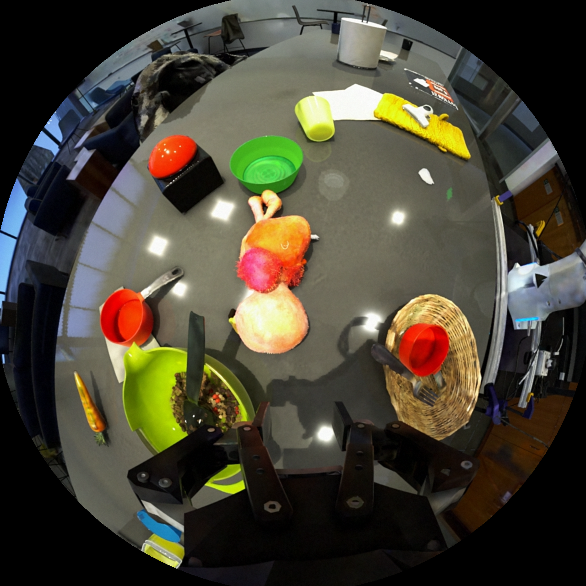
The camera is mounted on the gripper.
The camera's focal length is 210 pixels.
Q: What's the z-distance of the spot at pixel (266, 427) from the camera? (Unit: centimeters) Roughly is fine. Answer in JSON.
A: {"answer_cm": 11}
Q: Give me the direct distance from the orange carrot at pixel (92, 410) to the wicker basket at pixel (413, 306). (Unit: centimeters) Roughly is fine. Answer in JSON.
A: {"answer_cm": 61}
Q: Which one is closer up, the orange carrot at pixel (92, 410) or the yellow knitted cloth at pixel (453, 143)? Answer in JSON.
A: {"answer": "orange carrot"}
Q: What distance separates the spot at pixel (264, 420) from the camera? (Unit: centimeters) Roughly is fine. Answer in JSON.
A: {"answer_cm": 11}
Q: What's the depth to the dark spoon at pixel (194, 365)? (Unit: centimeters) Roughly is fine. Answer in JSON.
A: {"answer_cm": 19}
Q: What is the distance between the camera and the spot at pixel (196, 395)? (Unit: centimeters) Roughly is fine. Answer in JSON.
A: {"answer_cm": 20}
